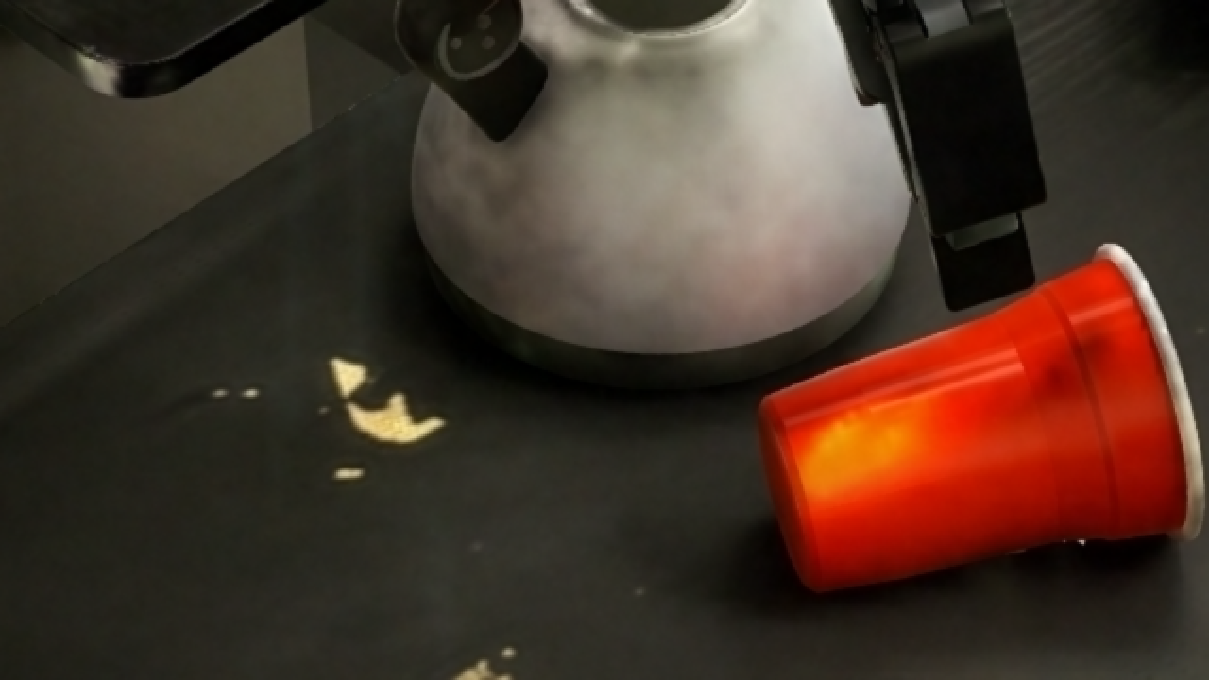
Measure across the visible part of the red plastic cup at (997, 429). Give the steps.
True size ≈ 10.9 cm
Edges: (769, 487), (1184, 383)
Apparent size = √((1184 - 769)² + (487 - 383)²) = 428 px
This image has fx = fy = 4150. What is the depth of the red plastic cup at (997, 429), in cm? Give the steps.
Depth = focal length · true size / apparent size = 4150 · 10.9 / 428 = 105.7 cm
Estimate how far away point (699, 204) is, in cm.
108.1
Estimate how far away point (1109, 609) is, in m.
1.05
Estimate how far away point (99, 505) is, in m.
1.09
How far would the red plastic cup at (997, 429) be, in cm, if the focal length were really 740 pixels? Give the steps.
Depth = focal length · true size / apparent size = 740 · 10.9 / 428 = 18.8 cm
